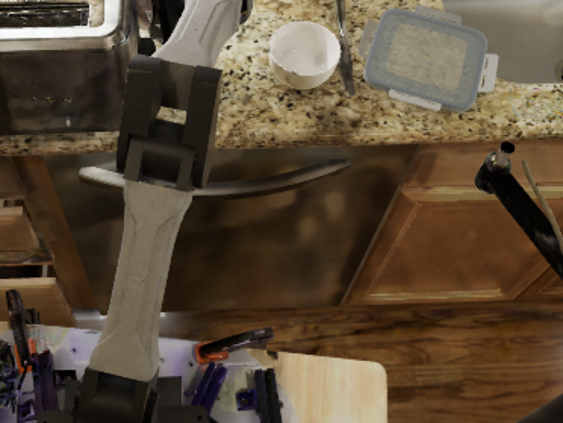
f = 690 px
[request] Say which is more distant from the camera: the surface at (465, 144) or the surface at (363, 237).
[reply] The surface at (363, 237)
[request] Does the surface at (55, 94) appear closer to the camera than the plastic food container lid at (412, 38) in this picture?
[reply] Yes
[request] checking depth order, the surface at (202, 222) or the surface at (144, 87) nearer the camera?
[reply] The surface at (144, 87)
